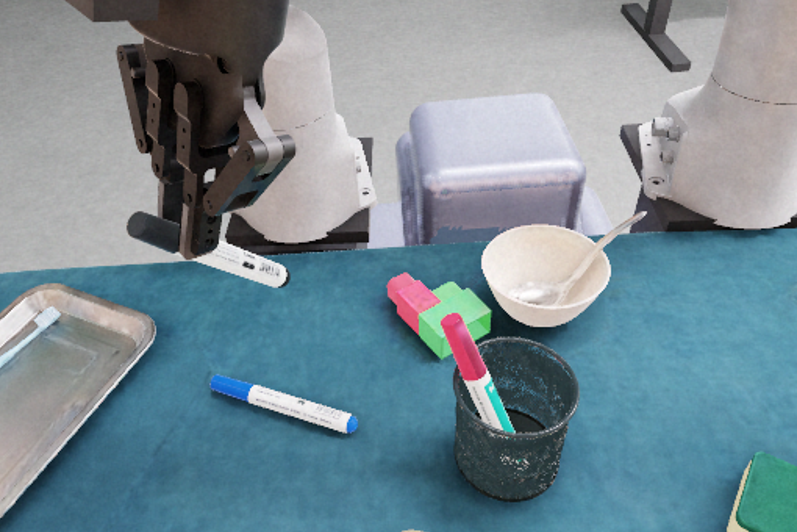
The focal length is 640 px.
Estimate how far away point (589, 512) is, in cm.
49.2
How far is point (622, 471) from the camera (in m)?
0.514
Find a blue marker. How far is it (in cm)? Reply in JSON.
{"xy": [336, 421], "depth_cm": 55.7}
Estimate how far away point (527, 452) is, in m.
0.458
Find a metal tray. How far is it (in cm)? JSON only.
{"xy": [22, 402], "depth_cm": 62.4}
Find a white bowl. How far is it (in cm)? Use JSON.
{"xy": [528, 243], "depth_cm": 66.5}
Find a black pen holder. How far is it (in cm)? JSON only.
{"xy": [547, 443], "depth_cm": 45.6}
